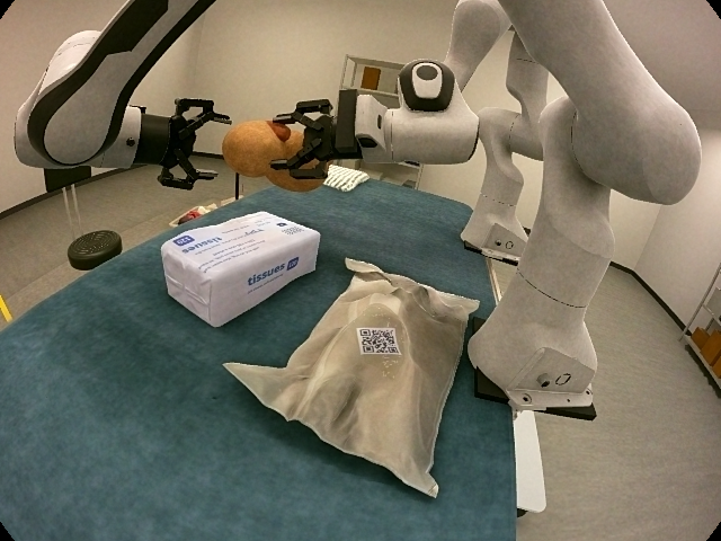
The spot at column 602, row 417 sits 115 cm from the camera.
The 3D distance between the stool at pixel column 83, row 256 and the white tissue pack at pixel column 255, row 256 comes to 111 cm.
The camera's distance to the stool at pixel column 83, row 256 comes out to 87 cm.
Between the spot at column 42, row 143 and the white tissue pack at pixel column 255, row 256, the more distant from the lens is the white tissue pack at pixel column 255, row 256.
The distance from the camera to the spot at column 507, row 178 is 69 cm.
